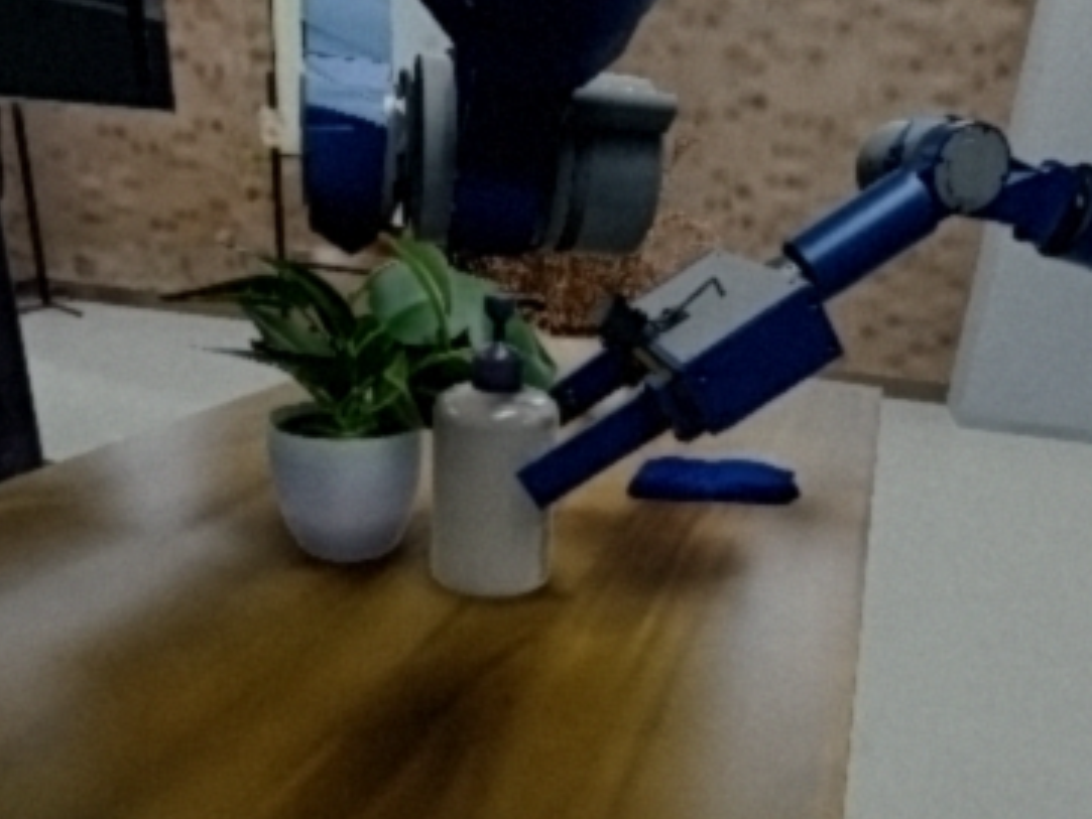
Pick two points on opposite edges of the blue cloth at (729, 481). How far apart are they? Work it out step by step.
True size ≈ 13.1 cm
Endpoints: (632, 477), (798, 484)
Size in the image = √((798 − 632)² + (484 − 477)²) = 166 px
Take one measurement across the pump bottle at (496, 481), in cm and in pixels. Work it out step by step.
True size ≈ 17.4 cm
Endpoints: (496, 293), (496, 595)
Size in the image = 595 − 293 = 302 px
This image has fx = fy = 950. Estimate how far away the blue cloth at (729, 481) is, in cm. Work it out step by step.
Distance = focal length × true size ÷ size in the image = 950 × 13.1 ÷ 166 = 75.0 cm
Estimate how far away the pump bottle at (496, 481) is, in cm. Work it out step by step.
Distance = focal length × true size ÷ size in the image = 950 × 17.4 ÷ 302 = 54.7 cm
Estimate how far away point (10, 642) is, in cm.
48.8
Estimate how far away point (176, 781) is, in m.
0.396
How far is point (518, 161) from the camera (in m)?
0.310
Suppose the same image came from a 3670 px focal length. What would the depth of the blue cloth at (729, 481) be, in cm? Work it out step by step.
Distance = focal length × true size ÷ size in the image = 3670 × 13.1 ÷ 166 = 289.6 cm
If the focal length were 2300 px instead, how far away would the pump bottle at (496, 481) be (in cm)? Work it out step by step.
Distance = focal length × true size ÷ size in the image = 2300 × 17.4 ÷ 302 = 132.5 cm
